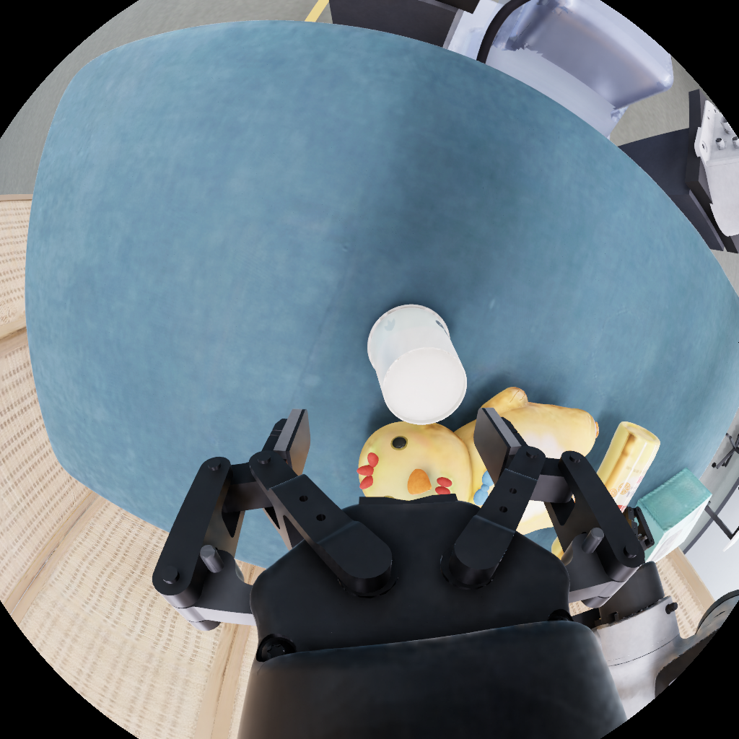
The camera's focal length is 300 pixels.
In the actual world, the paper cup seen at x=408, y=372 is how far from the point at x=382, y=177? Roughly is fine.
=> 16 centimeters
distance camera the point at x=103, y=333
Roughly is fine.
=> 25 centimeters
Can you tell how far the paper cup seen at x=408, y=372 is from the camera? Roughly is fine.
=> 18 centimeters
Depth estimate for the yellow bottle seen at x=629, y=466, please. Roughly is fine.
=> 22 centimeters
State how much farther from the camera the point at x=146, y=267 is than the point at x=426, y=481. Roughly is fine.
=> 4 centimeters
Where along the depth axis is the point at x=440, y=455, counting from the camera? Roughly is fine.
=> 21 centimeters
Taking depth into account, what's the distance between the yellow bottle seen at x=629, y=466 and the point at x=465, y=179? Roughly is fine.
=> 32 centimeters
Give me the range from the camera to the point at x=376, y=317. Roughly is fine.
=> 25 centimeters
